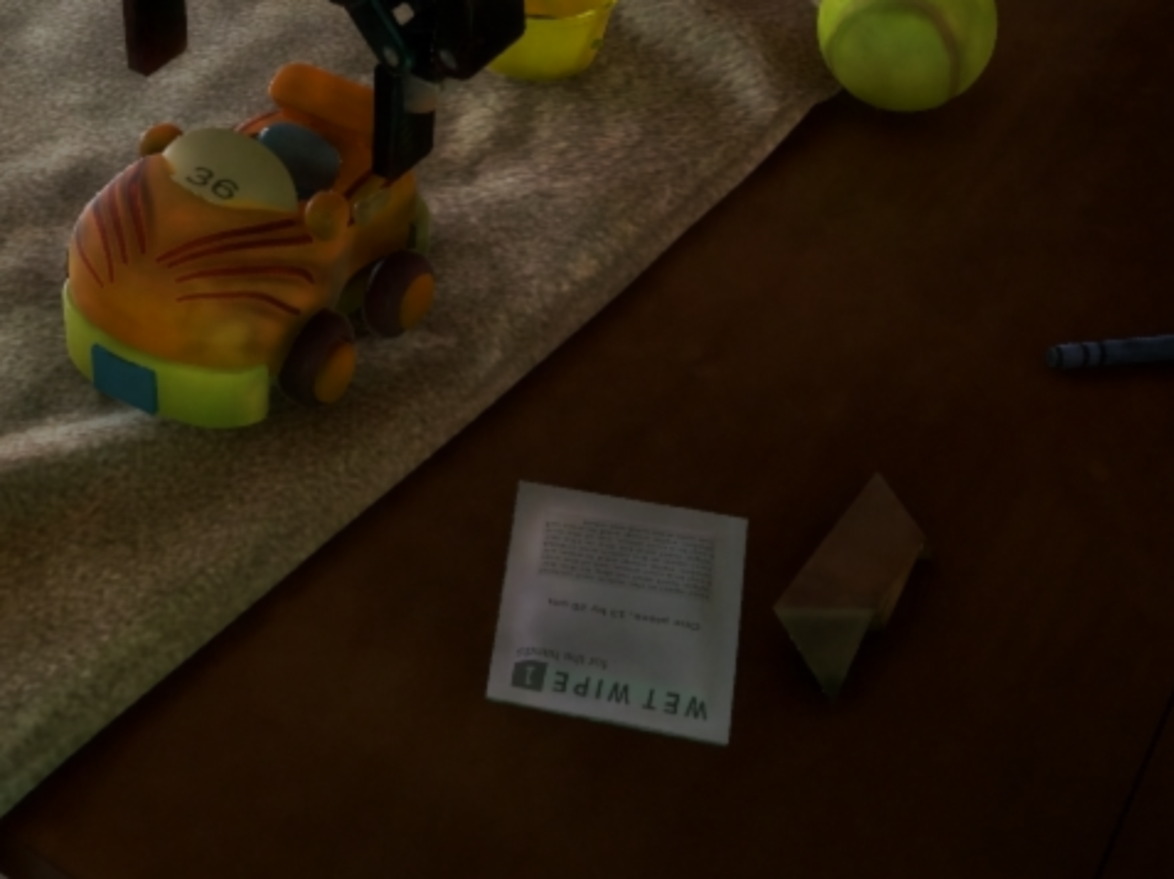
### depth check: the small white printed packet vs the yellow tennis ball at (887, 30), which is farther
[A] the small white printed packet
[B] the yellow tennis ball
[B] the yellow tennis ball

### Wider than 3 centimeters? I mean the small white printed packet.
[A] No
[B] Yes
[B] Yes

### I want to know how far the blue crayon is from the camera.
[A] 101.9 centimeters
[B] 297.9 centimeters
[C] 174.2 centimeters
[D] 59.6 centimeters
[D] 59.6 centimeters

